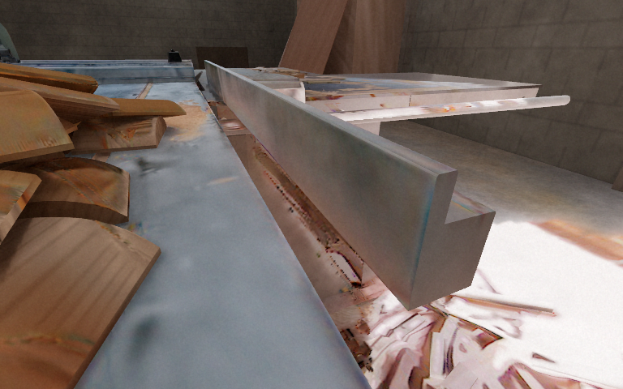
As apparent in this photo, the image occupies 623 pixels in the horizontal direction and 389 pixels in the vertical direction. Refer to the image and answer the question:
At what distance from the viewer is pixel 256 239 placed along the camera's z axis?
0.661 ft

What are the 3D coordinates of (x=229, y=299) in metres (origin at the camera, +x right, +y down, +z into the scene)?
(-0.044, 0.056, 0.153)

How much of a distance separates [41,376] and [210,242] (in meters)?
0.10

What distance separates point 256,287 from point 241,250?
36 mm

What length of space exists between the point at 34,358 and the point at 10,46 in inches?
55.61

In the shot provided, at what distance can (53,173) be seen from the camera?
0.756 ft

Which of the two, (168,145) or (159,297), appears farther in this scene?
(168,145)

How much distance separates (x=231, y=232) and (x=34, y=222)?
11.1cm

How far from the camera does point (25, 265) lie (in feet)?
0.44

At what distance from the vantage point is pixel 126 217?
0.716 ft

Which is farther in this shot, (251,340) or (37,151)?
(37,151)

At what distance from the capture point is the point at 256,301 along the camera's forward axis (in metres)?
0.15

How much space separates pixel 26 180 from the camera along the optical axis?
175 millimetres

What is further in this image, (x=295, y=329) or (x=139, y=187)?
(x=139, y=187)

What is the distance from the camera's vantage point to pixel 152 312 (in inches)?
5.71

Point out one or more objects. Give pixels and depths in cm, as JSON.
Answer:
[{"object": "light brown wooden block", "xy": [137, 107], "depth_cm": 40.6}]

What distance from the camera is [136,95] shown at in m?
0.81

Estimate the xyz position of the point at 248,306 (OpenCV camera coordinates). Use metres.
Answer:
(-0.033, 0.058, 0.149)
